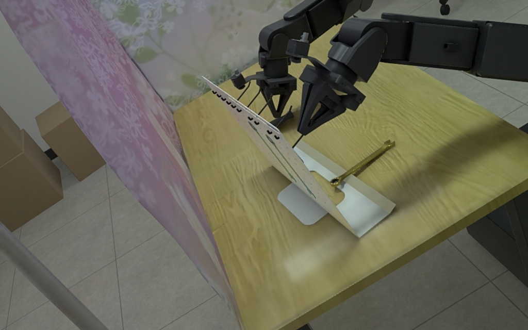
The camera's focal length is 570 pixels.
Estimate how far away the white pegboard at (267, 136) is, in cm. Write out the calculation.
True size ≈ 40.0 cm
Opposite edges: (209, 81), (367, 231)
Size in pixels = √((367 − 209)² + (231 − 81)²) = 218 px
Depth = focal length × true size ÷ size in pixels = 570 × 40.0 ÷ 218 = 104.6 cm
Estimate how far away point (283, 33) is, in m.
1.237
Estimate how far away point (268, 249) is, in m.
1.062
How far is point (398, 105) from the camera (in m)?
1.227
